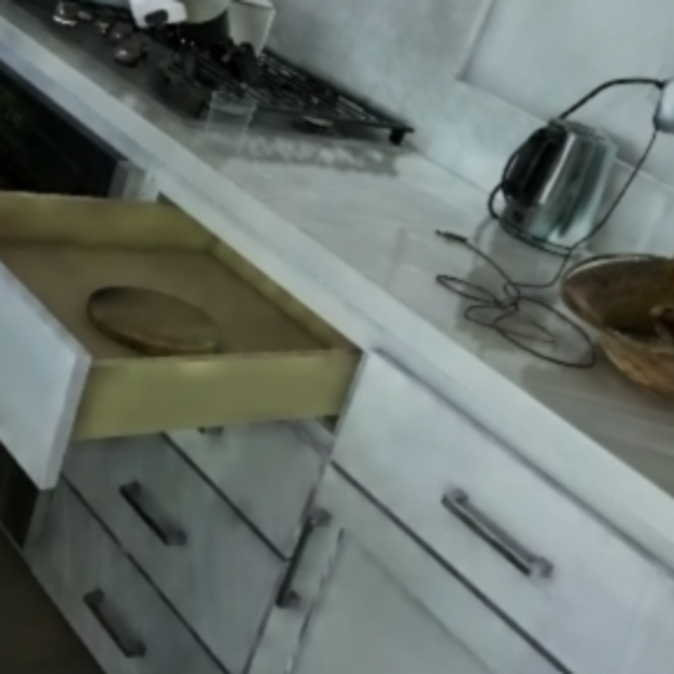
1.8 meters: is the drawer at pixel (434, 465) farther than that from the camera? -> no
how far away is the spot at pixel (253, 572) from the camera in this shot -> 1.58 meters
So how far away from us is the spot at pixel (197, 516) in this picture? -> 1.67 meters
